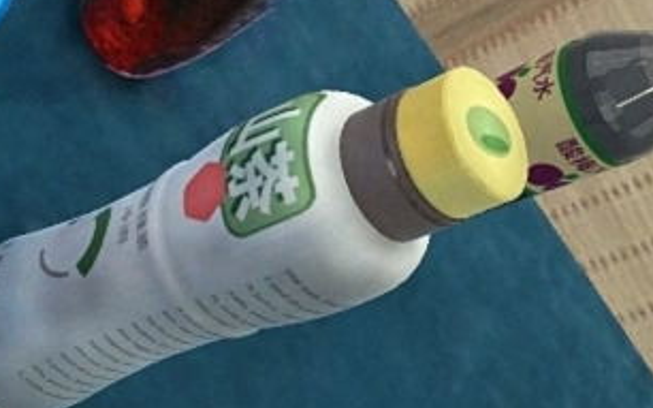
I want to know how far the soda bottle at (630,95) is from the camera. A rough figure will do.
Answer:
About 57 cm
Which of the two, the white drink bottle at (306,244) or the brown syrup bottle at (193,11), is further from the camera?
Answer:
The brown syrup bottle
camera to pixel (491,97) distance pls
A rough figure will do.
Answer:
About 37 cm
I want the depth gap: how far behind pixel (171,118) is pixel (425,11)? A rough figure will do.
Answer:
About 69 cm
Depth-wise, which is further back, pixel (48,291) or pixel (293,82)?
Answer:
Pixel (293,82)
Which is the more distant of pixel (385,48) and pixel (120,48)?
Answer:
Pixel (385,48)
